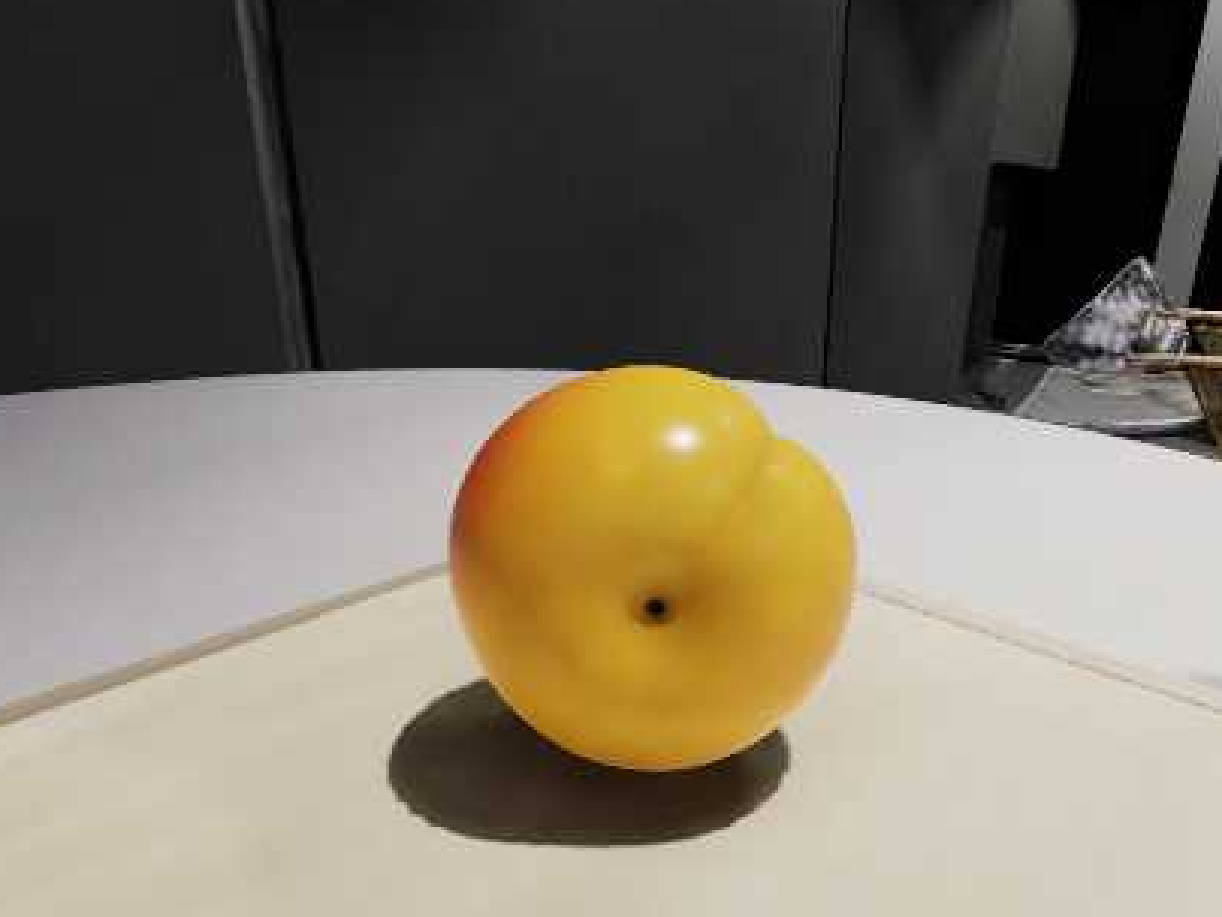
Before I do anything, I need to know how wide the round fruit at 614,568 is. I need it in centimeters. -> 5.7
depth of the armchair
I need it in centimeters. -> 186.9
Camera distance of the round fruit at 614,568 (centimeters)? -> 12.0
